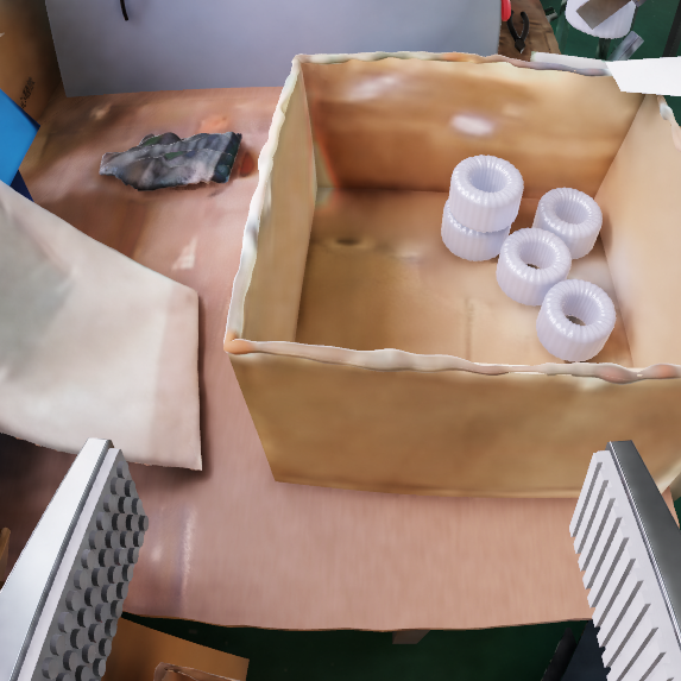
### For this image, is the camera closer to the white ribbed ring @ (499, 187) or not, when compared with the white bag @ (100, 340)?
No

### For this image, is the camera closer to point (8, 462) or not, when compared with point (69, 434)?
No

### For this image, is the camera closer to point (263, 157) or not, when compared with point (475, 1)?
Yes

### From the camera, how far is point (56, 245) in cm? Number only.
46.7

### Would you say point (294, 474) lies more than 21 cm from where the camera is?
Yes

